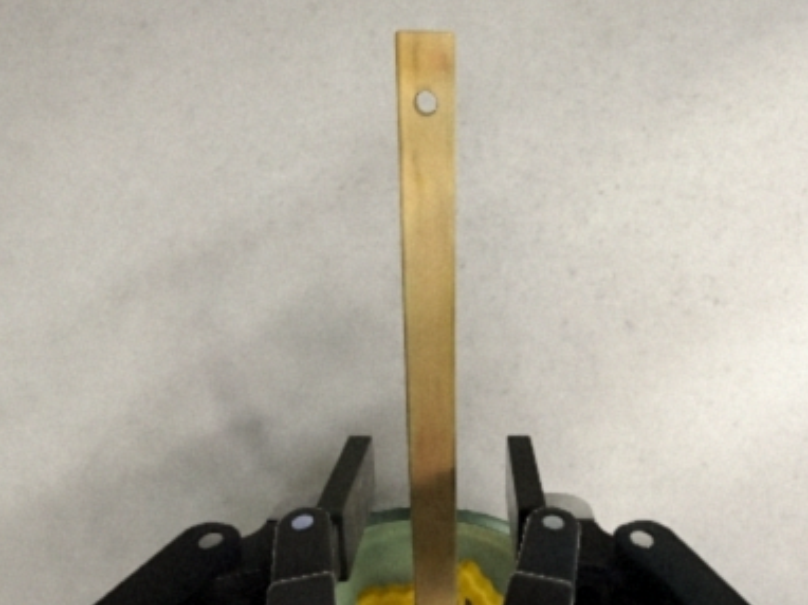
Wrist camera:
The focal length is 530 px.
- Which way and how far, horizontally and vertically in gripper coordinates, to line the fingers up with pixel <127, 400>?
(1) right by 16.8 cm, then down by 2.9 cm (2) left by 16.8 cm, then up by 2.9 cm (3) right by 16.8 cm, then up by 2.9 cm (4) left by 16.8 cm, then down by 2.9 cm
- (4) left by 16.8 cm, then down by 2.9 cm
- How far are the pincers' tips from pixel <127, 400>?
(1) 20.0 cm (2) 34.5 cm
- (1) 20.0 cm
